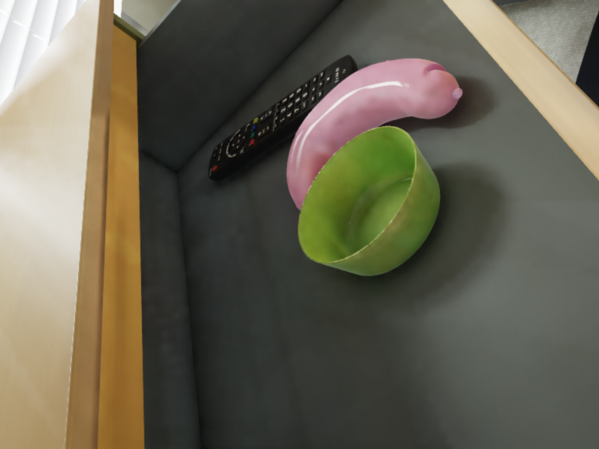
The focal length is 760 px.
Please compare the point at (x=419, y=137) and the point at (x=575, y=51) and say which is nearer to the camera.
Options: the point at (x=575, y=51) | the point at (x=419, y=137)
the point at (x=419, y=137)
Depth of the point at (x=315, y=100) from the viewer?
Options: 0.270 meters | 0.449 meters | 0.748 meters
0.748 meters
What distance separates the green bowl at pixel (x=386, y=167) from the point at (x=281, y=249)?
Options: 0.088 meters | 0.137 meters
0.137 meters
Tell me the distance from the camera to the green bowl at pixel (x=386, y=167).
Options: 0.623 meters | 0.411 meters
0.623 meters
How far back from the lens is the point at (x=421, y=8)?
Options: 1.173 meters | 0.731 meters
0.731 meters
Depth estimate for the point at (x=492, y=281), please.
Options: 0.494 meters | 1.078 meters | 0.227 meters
0.494 meters
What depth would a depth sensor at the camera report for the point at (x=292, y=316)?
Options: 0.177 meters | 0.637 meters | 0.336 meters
0.637 meters
